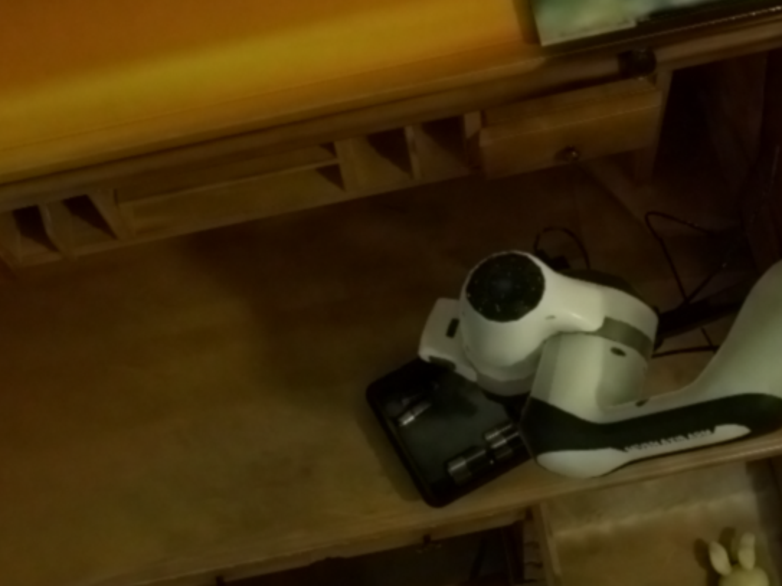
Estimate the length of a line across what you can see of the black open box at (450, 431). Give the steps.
Actual span ≈ 17.5 cm
Edge pixels: (410, 361), (481, 486)
Span in pixels = √((481 − 410)² + (486 − 361)²) = 144 px
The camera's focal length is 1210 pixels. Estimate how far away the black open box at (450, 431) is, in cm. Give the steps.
Depth = focal length × actual span ÷ span in pixels = 1210 × 17.5 ÷ 144 = 147.0 cm
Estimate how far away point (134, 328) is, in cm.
155.9
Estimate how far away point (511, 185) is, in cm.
158.4
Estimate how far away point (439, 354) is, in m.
1.197
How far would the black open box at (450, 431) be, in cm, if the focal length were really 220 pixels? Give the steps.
Depth = focal length × actual span ÷ span in pixels = 220 × 17.5 ÷ 144 = 26.7 cm
